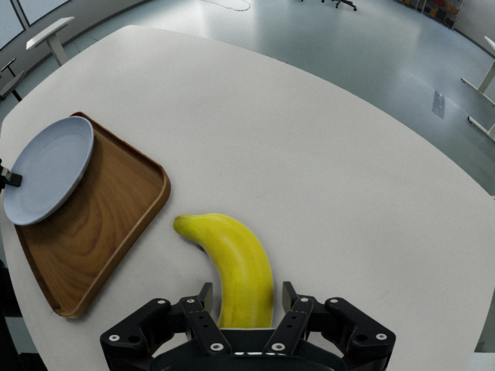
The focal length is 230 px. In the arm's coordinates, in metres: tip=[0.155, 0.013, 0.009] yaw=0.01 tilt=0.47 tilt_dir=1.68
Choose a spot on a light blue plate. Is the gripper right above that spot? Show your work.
Light blue plate: at (70, 152)
Where the gripper would land: (248, 292)
Error right in the image ≈ -0.275 m
Error up in the image ≈ 0.168 m
Image right, in the arm's axes = (cos(yaw), sin(yaw)) = (cos(0.01), sin(0.01)) = (1.000, 0.010)
Image up, in the arm's axes = (-sin(yaw), cos(yaw)) = (-0.010, 1.000)
Move = error right × image right + error up × image up = -0.275 × (1.000, 0.010) + 0.168 × (-0.010, 1.000) = (-0.277, 0.165) m
Target = tip + move = (0.155, 0.013) + (-0.277, 0.165) = (-0.122, 0.178) m
Distance to move = √((-0.277)² + 0.165²) = 0.322 m
Lined up (within 0.02 m)? 0.322 ≥ 0.02, so no
